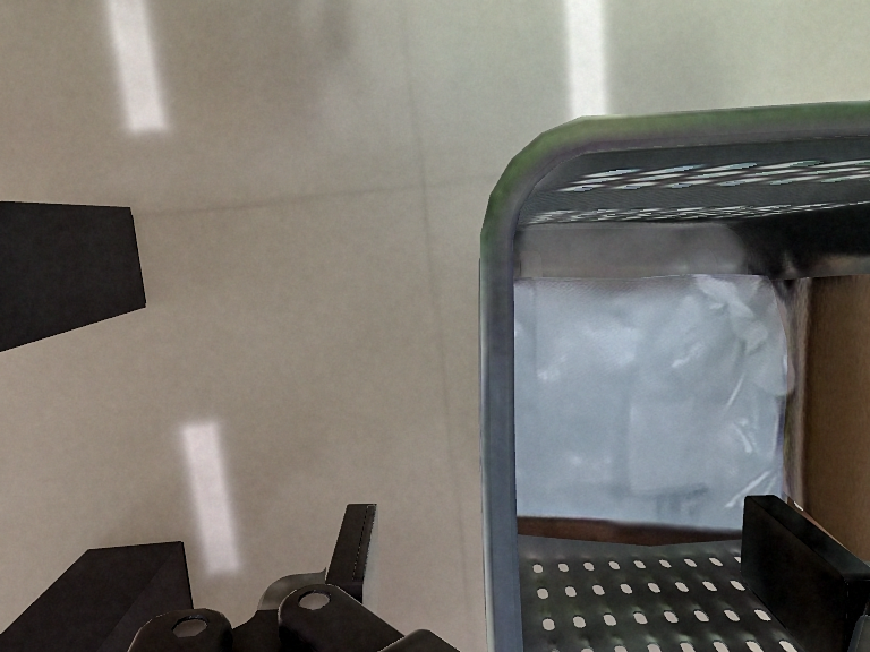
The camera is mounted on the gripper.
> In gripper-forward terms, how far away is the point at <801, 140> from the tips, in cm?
9.2
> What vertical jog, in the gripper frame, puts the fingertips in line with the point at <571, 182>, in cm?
up: 9.4
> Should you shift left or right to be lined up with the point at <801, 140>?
right
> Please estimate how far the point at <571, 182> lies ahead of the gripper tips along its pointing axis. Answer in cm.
19.3
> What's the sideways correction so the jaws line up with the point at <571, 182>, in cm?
right: 4.5
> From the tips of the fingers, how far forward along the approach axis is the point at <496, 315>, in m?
0.079
